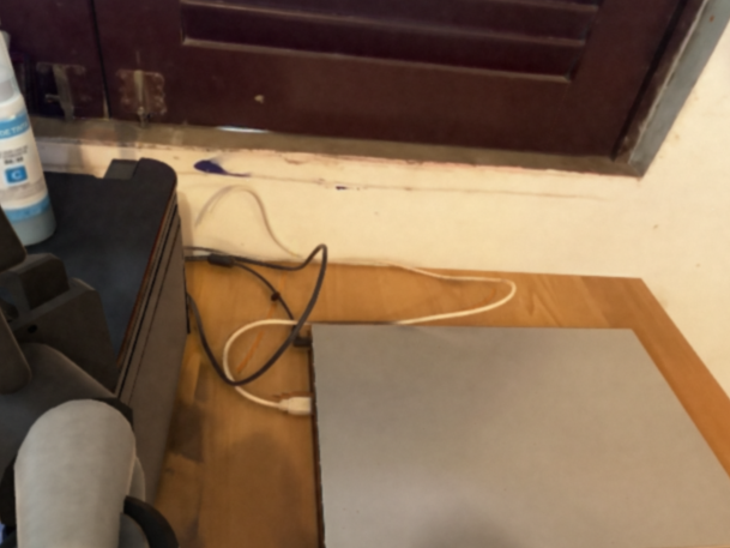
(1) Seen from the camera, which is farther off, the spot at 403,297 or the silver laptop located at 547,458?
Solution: The spot at 403,297.
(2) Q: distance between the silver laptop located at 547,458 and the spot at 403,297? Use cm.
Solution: 24.4 centimeters.
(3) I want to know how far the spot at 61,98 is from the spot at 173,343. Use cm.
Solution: 28.4 centimeters.
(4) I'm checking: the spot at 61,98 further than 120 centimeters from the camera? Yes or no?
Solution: No.
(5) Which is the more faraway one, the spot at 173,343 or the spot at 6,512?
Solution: The spot at 173,343.
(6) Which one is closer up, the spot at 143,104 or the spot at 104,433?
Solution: The spot at 104,433.
